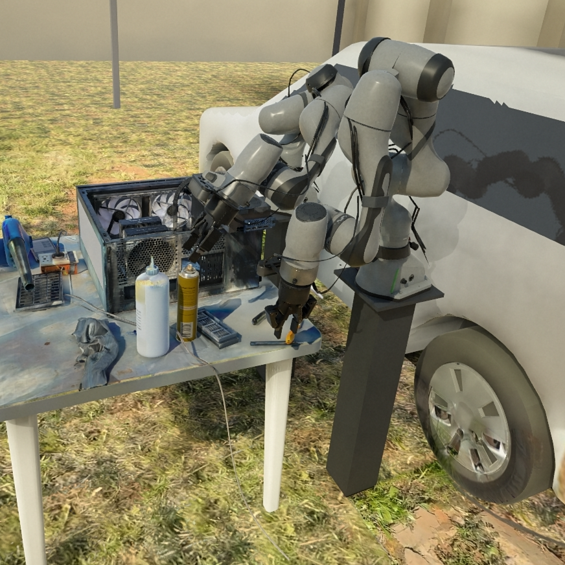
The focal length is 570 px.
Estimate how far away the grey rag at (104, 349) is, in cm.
135.6
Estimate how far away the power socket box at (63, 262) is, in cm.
169.5
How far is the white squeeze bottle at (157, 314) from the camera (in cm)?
136.5
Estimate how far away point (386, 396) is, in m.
1.801
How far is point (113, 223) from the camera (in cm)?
195.0
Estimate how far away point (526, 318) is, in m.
1.641
